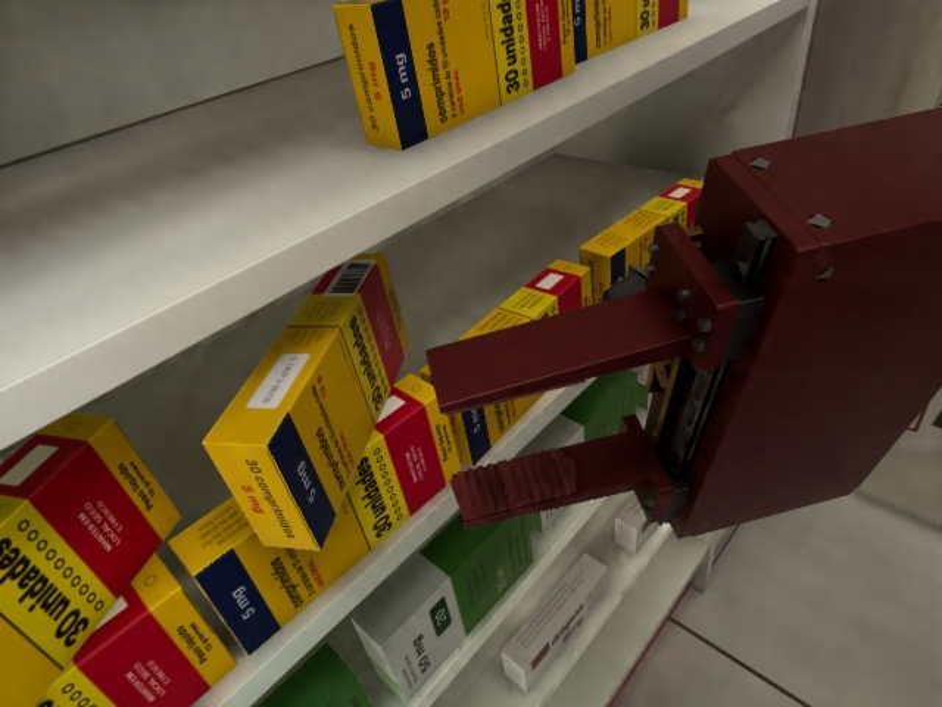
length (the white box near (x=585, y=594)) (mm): 124
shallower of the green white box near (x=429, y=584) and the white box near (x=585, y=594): green white box
